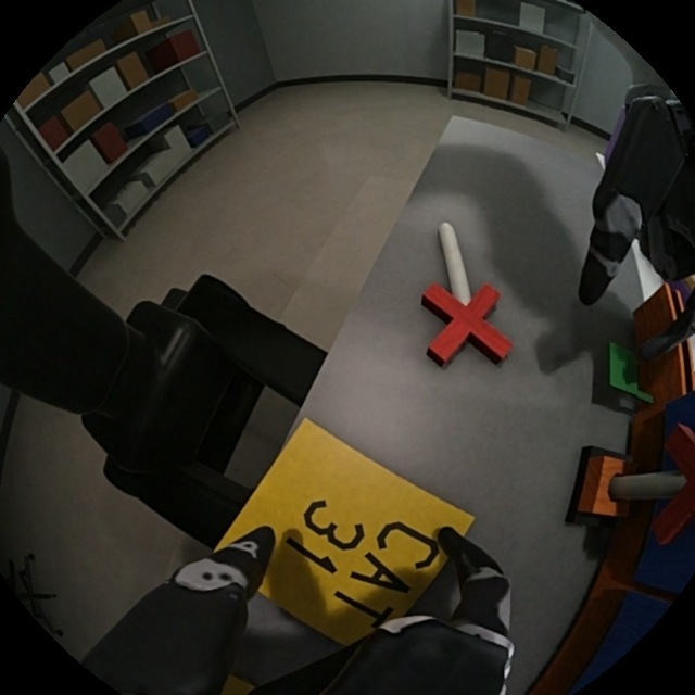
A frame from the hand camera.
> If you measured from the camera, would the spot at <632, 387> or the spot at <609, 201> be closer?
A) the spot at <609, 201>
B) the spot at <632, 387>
A
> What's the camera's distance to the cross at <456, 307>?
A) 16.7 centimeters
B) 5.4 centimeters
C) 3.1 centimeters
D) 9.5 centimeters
A
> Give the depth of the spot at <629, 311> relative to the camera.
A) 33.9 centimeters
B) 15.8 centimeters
B
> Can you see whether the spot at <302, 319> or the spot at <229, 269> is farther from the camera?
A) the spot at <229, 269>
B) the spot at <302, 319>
A
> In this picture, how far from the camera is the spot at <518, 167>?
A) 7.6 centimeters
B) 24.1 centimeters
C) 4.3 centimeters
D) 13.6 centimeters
B
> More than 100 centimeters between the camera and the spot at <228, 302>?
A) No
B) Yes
A
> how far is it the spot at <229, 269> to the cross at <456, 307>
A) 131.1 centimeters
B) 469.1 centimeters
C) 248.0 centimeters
A
